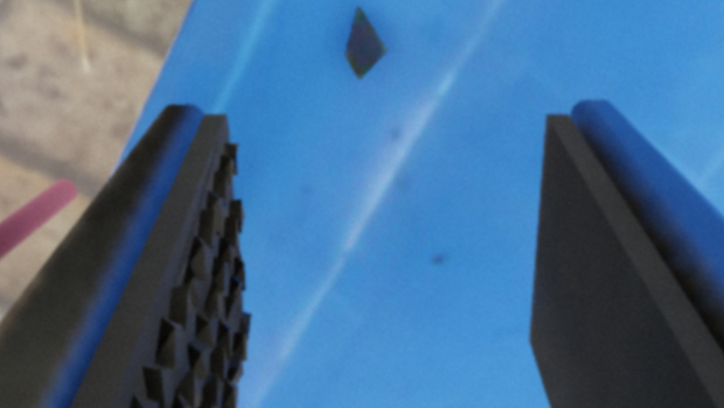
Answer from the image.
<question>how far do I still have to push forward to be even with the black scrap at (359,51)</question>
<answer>0.080 m</answer>
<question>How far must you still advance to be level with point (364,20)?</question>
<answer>0.080 m</answer>
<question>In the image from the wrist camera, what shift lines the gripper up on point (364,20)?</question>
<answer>left: 0.001 m; up: 0.003 m</answer>
